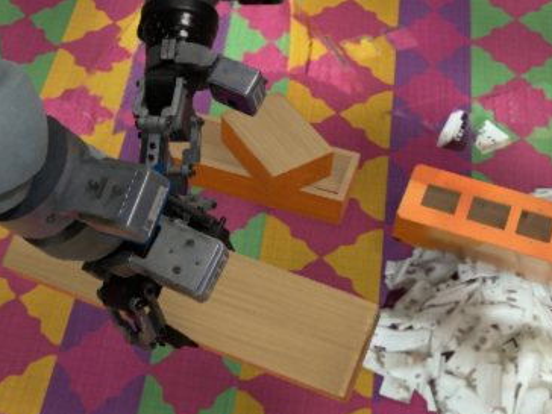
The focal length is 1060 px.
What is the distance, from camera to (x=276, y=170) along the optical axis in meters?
1.114

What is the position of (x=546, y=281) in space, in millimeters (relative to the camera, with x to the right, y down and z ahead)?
(269, 74, 1068)

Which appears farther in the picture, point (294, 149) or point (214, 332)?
point (294, 149)

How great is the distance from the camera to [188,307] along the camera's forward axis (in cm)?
82.4

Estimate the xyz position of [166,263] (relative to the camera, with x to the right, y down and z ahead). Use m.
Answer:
(-0.073, 0.037, 0.700)

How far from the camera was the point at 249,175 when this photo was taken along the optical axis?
45.74 inches

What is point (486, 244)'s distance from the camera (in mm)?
1062

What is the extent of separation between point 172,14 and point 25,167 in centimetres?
33.4

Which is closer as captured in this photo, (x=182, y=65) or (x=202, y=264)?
(x=202, y=264)

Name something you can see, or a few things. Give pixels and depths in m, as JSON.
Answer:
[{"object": "loose switch", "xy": [458, 143], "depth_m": 1.248}, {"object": "small wooden box", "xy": [260, 143], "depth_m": 1.141}]

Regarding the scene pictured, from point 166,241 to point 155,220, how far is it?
79 millimetres

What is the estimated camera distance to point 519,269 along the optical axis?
106.9 cm

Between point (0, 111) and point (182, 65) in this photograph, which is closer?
point (0, 111)

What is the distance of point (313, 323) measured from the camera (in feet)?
2.650

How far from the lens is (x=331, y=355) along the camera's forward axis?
79.9cm

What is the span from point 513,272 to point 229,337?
381 millimetres

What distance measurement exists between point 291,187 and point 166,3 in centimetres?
31.0

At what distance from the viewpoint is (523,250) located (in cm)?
104.7
